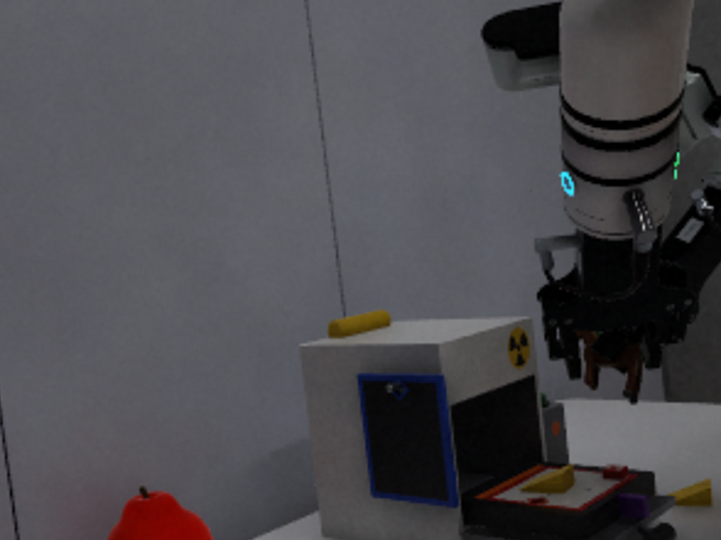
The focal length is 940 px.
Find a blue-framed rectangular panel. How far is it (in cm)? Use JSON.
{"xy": [423, 445], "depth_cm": 71.3}
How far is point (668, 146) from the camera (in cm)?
46.3
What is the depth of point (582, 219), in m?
0.51
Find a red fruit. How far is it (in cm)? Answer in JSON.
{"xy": [160, 533], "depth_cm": 69.1}
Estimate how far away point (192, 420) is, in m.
0.84
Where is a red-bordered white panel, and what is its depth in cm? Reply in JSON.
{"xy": [599, 487], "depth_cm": 72.7}
